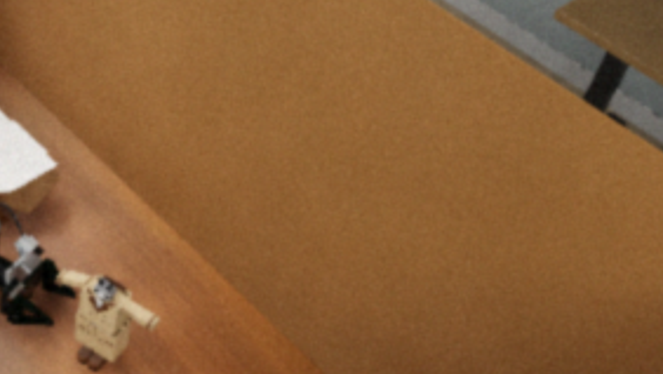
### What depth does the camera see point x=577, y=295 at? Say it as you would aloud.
four feet

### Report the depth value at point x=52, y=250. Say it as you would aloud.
six feet

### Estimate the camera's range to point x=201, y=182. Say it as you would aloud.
six feet

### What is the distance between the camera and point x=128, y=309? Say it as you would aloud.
five feet

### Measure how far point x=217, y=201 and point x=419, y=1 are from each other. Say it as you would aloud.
two feet

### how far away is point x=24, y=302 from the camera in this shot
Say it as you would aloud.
five feet

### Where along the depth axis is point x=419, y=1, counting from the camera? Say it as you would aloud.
four feet

